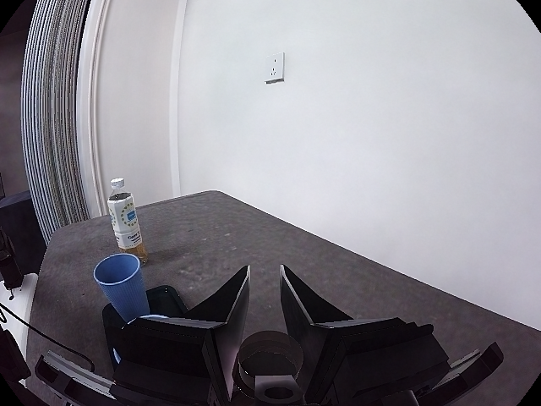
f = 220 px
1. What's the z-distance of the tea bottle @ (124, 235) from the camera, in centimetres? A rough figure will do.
40
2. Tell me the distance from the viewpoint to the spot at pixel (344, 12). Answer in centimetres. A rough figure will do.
39
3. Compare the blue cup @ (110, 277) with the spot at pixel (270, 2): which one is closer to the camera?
blue cup @ (110, 277)
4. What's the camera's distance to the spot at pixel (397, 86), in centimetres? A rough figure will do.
37
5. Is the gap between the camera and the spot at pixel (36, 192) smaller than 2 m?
Yes.
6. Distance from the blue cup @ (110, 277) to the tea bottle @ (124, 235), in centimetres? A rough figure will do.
13
